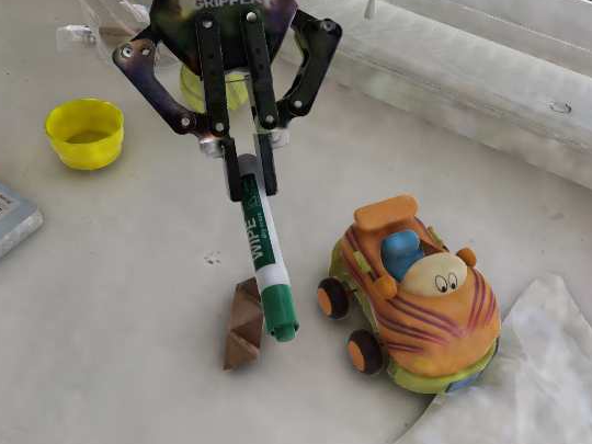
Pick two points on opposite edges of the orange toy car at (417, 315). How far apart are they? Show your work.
Actual size ~ 12.5 cm
Edge pixels: (356, 209), (460, 389)
Size in the image = sqrt((460 - 356)**2 + (389 - 209)**2) = 208 px
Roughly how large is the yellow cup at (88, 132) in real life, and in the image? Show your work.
Actual size ~ 5.7 cm
Edge pixels: (55, 149), (122, 115)
Size in the image = sqrt((122 - 55)**2 + (149 - 115)**2) = 75 px
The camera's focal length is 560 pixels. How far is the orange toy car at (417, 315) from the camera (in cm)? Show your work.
Distance = focal length * actual size / size in the image = 560 * 12.5 / 208 = 33.7 cm
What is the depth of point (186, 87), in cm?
48.2
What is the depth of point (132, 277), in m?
0.386
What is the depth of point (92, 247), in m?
0.400
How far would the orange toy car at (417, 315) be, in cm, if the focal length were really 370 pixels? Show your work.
Distance = focal length * actual size / size in the image = 370 * 12.5 / 208 = 22.2 cm
